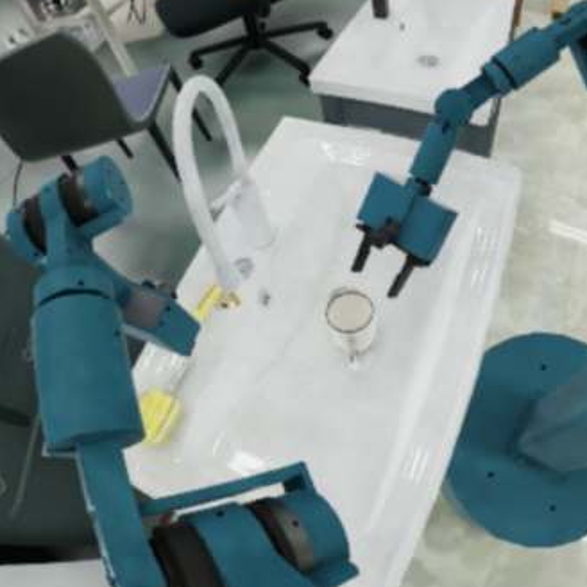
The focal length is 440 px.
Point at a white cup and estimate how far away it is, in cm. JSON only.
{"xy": [353, 324], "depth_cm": 78.5}
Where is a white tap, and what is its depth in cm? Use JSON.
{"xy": [249, 221], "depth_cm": 65.0}
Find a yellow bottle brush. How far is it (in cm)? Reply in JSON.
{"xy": [167, 408], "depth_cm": 57.4}
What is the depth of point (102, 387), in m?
0.237
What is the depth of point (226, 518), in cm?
23.7
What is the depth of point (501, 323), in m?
1.379
